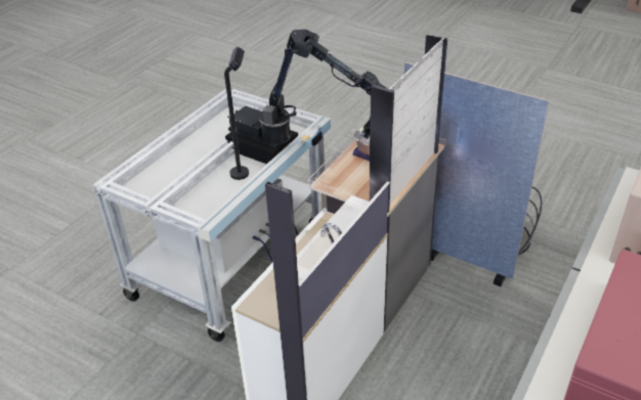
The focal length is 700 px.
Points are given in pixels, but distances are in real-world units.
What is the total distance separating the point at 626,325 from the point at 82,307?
1.83m

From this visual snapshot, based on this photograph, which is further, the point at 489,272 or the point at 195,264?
the point at 489,272

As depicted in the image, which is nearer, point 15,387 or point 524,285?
point 15,387

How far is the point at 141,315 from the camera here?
240.9cm

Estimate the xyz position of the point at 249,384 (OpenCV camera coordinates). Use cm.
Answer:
(-20.1, 52.6, 201.5)

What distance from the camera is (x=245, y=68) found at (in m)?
3.74

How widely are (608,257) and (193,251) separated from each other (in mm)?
1304

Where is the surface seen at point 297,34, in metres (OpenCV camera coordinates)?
(-0.064, -0.475, 2.013)

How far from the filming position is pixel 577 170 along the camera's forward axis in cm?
296.3

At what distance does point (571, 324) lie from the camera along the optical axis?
1397 mm

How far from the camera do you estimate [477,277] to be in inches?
97.91

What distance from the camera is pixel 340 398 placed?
211.7 cm

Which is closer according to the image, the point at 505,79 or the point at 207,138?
the point at 207,138

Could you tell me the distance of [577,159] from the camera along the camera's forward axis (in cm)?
302.7

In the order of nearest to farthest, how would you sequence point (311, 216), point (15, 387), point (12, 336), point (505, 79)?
point (15, 387), point (12, 336), point (311, 216), point (505, 79)

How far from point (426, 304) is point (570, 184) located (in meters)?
0.95

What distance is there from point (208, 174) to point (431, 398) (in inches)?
38.35

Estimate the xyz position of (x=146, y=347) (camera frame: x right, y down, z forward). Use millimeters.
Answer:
(-558, 476, 2301)

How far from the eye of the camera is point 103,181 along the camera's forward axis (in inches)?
84.82

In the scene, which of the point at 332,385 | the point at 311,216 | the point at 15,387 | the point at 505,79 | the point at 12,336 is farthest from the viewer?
the point at 505,79

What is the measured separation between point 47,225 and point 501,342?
1.77 meters

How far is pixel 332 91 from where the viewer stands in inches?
138.95

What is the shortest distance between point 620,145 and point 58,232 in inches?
95.02
